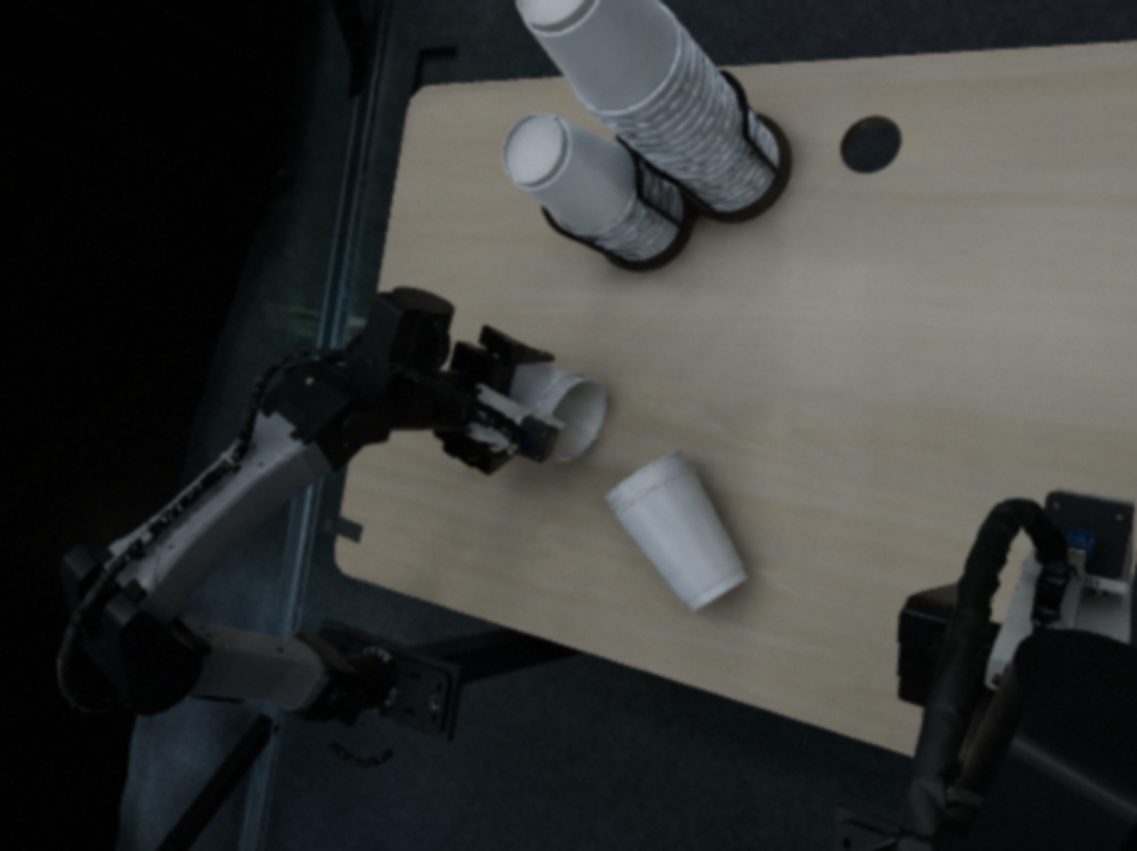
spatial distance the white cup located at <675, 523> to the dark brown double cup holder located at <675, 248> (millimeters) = 276
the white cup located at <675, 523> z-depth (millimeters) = 842
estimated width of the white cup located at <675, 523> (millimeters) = 74
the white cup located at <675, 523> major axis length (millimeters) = 110
